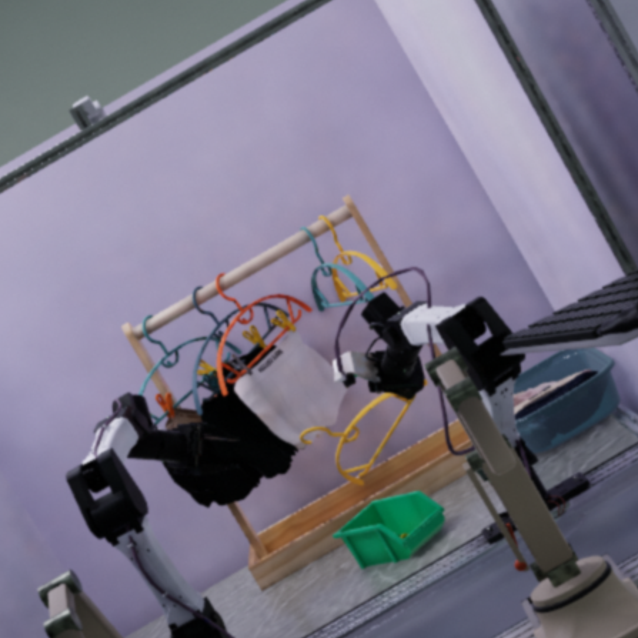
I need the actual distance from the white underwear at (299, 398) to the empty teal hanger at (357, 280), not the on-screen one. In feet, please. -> The empty teal hanger at (357, 280) lies at a distance from the white underwear at (299, 398) of about 1.0 ft.
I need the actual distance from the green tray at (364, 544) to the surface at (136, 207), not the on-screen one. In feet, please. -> The surface at (136, 207) lies at a distance from the green tray at (364, 544) of about 3.1 ft.
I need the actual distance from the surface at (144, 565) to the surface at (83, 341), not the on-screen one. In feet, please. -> The surface at (83, 341) lies at a distance from the surface at (144, 565) of about 2.9 ft.
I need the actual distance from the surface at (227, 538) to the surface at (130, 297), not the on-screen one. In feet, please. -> The surface at (130, 297) lies at a distance from the surface at (227, 538) of about 1.8 ft.
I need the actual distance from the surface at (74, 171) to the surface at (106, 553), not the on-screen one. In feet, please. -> The surface at (106, 553) lies at a distance from the surface at (74, 171) of about 2.7 ft.
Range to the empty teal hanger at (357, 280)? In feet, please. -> The camera is separated from the empty teal hanger at (357, 280) by 11.1 ft.
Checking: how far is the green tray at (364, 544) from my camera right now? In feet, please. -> The estimated depth of the green tray at (364, 544) from the camera is 10.5 ft.
